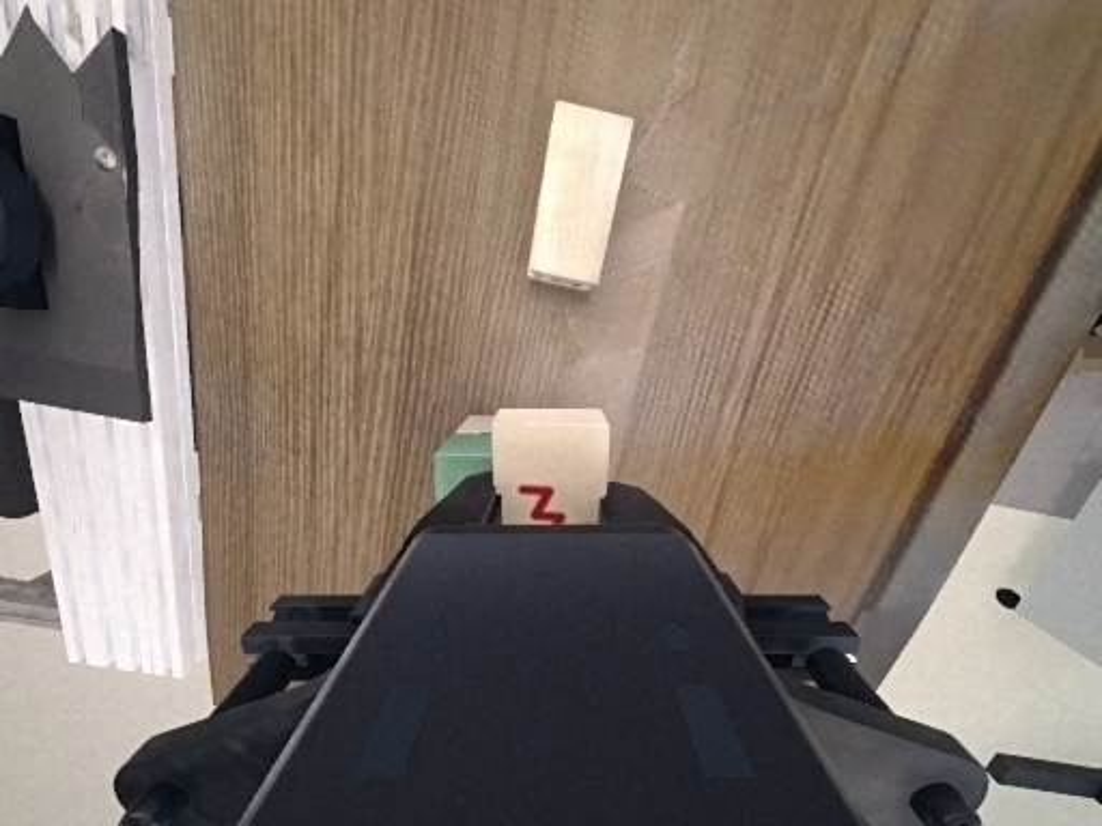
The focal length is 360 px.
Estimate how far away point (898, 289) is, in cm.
17.9
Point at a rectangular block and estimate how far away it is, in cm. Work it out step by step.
Location: (590, 138)
Edges: (542, 187), (615, 202)
Span in pixels = √((615 − 542)² + (202 − 187)²) = 75 px
Real span ≈ 2.9 cm
Depth = focal length × real span ÷ span in pixels = 360 × 2.9 ÷ 75 = 13.9 cm
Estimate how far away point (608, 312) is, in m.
0.182
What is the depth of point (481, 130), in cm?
16.1
